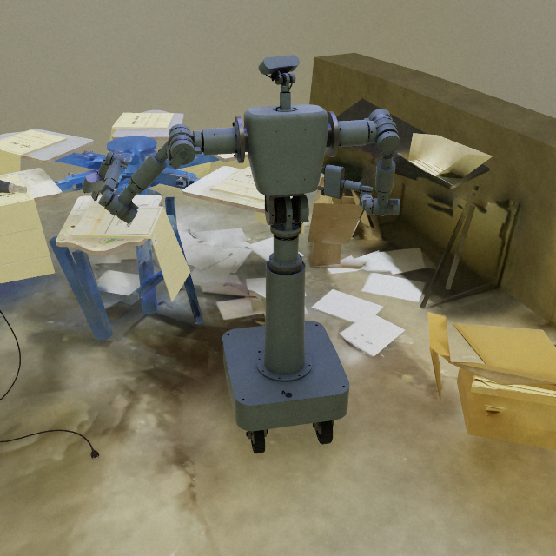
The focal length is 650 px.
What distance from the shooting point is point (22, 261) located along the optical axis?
119.16 inches

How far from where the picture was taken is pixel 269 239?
470.5 cm

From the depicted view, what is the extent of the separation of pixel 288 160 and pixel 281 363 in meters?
0.906

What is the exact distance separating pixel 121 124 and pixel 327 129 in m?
2.014

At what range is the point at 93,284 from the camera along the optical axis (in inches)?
138.46

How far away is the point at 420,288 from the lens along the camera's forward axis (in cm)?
412.0

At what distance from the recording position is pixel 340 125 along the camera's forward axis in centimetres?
239.1

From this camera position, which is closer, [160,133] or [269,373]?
[269,373]

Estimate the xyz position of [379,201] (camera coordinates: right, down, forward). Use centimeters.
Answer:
(42.1, -31.6, 270.2)

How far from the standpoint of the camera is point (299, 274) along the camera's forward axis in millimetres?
2590

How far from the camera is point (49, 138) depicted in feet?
12.247

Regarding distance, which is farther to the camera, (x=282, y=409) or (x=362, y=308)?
(x=362, y=308)

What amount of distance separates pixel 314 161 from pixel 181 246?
4.726 ft

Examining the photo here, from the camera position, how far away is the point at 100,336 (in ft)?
11.905

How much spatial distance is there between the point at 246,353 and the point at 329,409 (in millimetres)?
471

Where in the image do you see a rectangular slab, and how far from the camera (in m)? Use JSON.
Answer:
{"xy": [97, 227], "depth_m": 2.737}

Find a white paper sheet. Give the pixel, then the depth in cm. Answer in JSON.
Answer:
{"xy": [373, 332], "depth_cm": 370.6}

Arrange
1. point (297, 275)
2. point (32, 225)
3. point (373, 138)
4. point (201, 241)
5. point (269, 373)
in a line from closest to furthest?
point (373, 138) → point (297, 275) → point (269, 373) → point (32, 225) → point (201, 241)

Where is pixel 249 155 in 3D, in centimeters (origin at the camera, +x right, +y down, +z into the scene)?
(-10.3, -44.5, 237.0)
